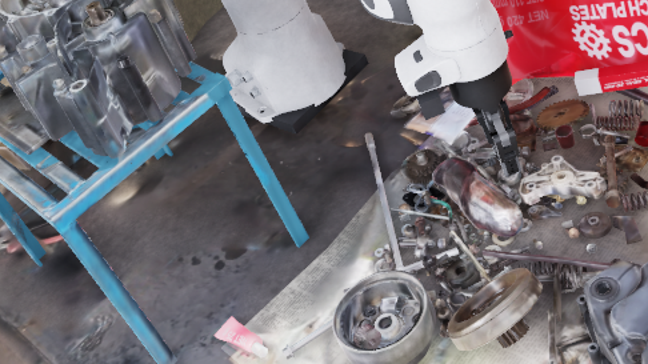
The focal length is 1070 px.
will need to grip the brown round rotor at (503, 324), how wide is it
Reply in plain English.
Approximately 11.1 centimetres.
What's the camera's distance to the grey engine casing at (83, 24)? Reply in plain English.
About 116.7 centimetres.
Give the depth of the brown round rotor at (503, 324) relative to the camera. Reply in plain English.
Close to 109.1 centimetres.
